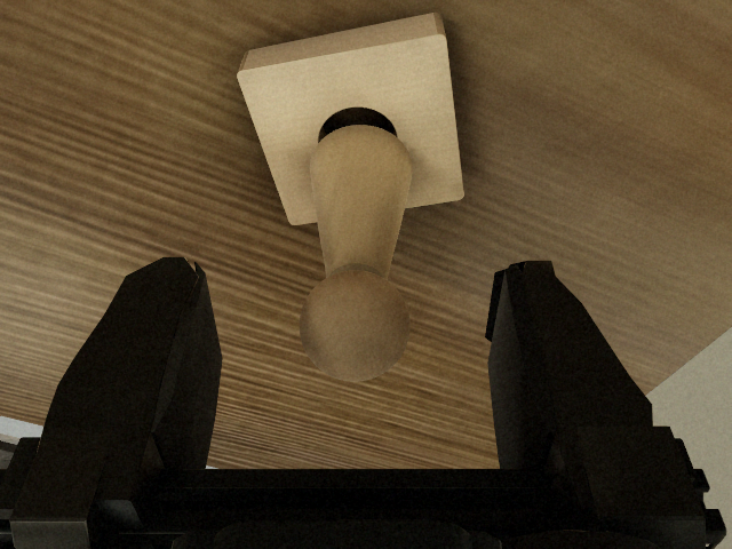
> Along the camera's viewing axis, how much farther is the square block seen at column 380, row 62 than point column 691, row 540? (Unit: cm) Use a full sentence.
The square block seen at column 380, row 62 is 6.1 centimetres farther back.
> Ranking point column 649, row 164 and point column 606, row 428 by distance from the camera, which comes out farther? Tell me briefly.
Point column 649, row 164, I'd say.
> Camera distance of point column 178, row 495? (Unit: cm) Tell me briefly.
9.6 centimetres.
